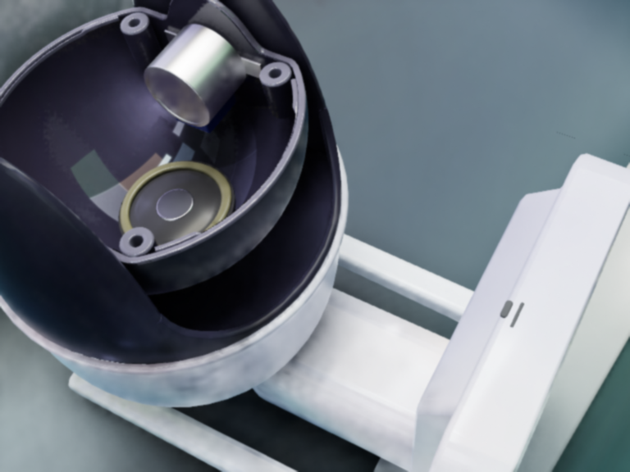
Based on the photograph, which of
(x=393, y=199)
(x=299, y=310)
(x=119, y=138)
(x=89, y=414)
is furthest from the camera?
(x=393, y=199)

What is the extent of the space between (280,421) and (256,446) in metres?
0.01

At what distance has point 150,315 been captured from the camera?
0.853 ft

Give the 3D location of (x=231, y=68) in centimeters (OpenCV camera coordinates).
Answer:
(-2.5, -5.0, 28.8)

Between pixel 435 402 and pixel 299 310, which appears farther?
pixel 299 310

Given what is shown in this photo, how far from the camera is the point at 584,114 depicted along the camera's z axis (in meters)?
0.47

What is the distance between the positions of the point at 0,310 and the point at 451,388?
0.723 feet

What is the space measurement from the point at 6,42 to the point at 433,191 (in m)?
0.21

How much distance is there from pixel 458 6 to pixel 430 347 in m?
0.22

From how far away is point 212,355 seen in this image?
0.28 meters

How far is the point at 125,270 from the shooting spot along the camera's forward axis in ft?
0.81

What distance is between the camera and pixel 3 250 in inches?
9.97

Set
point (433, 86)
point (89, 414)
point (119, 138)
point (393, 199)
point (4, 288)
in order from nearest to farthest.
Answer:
1. point (4, 288)
2. point (119, 138)
3. point (89, 414)
4. point (393, 199)
5. point (433, 86)

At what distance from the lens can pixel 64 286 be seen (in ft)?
0.83

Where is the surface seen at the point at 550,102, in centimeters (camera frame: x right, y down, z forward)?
(11.5, -6.5, 46.8)

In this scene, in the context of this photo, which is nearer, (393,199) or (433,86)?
(393,199)

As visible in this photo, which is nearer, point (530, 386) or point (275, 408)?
point (530, 386)

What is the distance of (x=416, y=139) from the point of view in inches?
17.69

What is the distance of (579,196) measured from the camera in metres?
0.26

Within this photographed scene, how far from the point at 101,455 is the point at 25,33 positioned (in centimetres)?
16.2

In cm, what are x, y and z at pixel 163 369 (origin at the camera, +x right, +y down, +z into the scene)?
(-4.5, 4.0, 28.3)

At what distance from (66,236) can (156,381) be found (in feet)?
0.24

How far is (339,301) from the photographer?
0.35 metres
